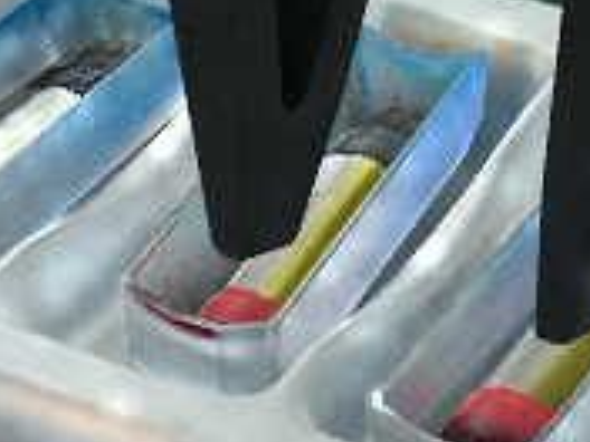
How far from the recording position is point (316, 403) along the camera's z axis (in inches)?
16.43

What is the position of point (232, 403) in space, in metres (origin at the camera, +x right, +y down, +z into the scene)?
(-0.008, 0.025, 0.412)

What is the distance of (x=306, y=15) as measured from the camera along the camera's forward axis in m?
0.303

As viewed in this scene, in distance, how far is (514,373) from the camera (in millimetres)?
425

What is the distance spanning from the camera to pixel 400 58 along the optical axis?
489 mm

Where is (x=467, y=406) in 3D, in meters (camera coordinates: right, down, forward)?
(0.024, 0.026, 0.420)

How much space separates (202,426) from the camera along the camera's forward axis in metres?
0.408

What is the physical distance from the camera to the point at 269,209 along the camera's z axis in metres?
0.300

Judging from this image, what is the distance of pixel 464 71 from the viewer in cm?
47.6

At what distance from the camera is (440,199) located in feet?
1.597

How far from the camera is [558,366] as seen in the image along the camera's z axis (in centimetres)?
42.6

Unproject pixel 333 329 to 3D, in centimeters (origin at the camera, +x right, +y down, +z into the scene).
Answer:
(0.5, 1.6, 42.8)
